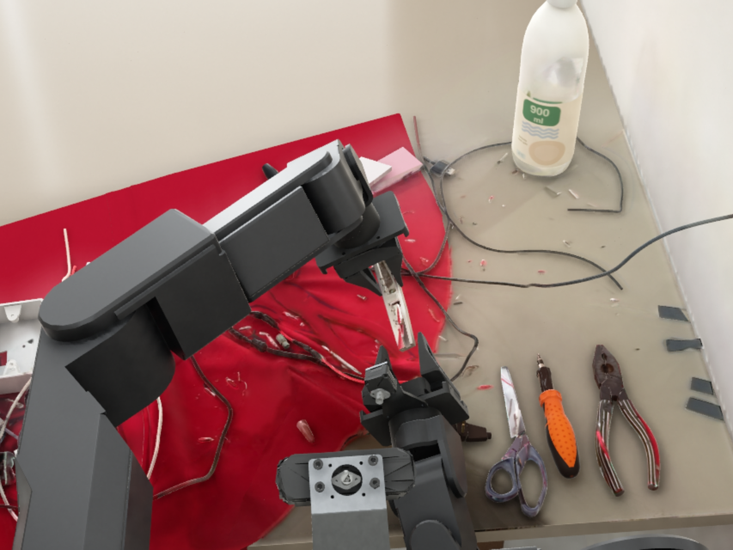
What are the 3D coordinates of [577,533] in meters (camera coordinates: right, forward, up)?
(0.230, 1.377, -0.282)

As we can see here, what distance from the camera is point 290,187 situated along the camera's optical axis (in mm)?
1183

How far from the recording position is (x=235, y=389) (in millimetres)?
1491

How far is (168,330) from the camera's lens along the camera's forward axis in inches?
44.58

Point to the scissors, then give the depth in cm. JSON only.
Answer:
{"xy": [517, 455], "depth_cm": 141.5}

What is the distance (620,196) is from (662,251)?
0.360 feet

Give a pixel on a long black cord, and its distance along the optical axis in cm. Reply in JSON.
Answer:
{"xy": [545, 285], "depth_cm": 144.1}

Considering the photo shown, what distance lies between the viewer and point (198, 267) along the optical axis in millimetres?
1113

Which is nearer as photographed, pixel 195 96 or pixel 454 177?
pixel 454 177

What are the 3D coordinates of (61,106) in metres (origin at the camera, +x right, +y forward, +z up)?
(-0.455, 1.872, 0.252)

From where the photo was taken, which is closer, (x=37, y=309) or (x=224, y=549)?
(x=224, y=549)

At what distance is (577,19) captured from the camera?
160.0 centimetres

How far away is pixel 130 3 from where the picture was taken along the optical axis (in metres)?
2.06

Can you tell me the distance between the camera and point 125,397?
3.636ft

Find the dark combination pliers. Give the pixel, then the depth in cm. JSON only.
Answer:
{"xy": [615, 388], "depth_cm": 148.1}

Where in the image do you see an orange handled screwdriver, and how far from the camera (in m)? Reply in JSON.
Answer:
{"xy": [566, 455], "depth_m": 1.388}

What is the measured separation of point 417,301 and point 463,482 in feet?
1.21

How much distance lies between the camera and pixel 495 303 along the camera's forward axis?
159.2cm

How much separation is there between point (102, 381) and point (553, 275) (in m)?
0.72

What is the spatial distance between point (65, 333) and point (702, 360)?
804mm

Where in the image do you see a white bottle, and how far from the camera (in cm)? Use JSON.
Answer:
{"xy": [556, 44], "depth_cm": 160.3}

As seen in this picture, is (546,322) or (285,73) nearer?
(546,322)
